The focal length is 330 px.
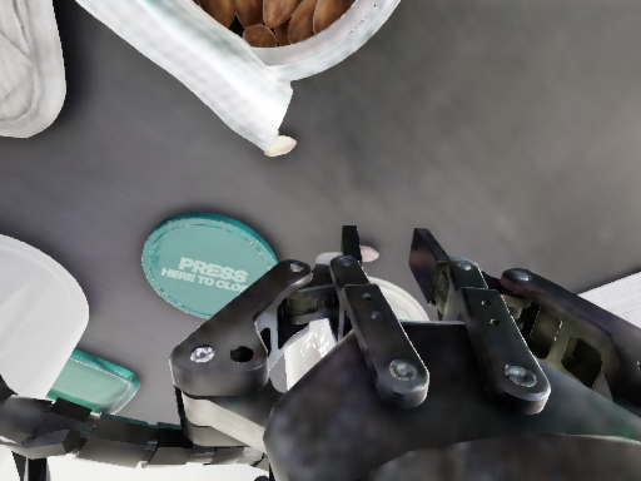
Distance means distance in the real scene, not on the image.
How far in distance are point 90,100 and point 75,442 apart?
0.500 ft

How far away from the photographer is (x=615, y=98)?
154 mm

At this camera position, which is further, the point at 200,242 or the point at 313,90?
the point at 200,242

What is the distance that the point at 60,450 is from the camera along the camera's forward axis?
7.0 centimetres

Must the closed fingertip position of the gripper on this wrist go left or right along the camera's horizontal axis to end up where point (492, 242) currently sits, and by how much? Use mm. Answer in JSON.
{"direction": "right", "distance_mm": 73}

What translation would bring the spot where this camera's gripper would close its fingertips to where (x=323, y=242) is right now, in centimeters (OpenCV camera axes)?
(-3.0, -0.1, 3.4)

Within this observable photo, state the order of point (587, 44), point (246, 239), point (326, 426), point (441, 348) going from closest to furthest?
1. point (326, 426)
2. point (441, 348)
3. point (587, 44)
4. point (246, 239)

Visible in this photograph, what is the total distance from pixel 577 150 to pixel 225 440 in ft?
0.657

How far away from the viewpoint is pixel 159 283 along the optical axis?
22.0cm

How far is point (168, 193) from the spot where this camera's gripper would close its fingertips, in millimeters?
123

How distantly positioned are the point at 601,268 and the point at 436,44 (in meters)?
0.180

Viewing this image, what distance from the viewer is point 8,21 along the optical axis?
0.127m

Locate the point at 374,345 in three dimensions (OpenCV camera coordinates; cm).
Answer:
(1.3, 2.5, 7.9)

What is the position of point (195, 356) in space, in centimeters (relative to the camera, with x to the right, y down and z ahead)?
(-3.0, 2.8, 8.0)

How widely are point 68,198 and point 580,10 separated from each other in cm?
26.6

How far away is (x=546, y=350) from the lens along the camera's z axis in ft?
0.385

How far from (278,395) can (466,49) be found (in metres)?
0.154

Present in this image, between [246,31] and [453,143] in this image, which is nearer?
[246,31]

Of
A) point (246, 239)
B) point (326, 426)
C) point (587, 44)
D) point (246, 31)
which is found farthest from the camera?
point (246, 239)

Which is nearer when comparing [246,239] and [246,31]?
[246,31]

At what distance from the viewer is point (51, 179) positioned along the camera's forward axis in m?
0.185

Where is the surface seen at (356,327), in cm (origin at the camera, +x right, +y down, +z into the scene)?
(0.9, 2.3, 8.9)

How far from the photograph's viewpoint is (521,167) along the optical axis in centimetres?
17.4

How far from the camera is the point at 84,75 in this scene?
0.153 m

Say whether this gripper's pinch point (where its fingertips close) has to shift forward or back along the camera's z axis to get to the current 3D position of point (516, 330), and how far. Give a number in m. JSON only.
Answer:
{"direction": "back", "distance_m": 0.085}

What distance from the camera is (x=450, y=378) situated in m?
0.079

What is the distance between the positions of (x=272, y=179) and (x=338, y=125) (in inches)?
1.81
